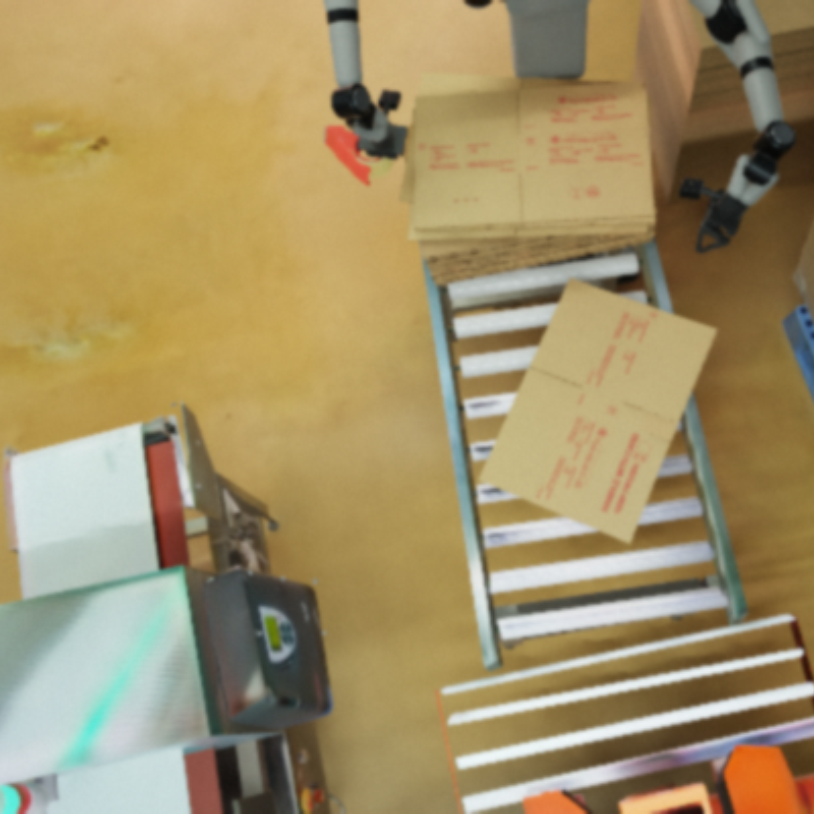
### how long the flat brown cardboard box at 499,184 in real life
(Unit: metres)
about 0.53 meters

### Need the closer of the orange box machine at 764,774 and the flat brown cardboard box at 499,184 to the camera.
the orange box machine

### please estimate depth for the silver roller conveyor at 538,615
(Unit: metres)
about 2.01 meters

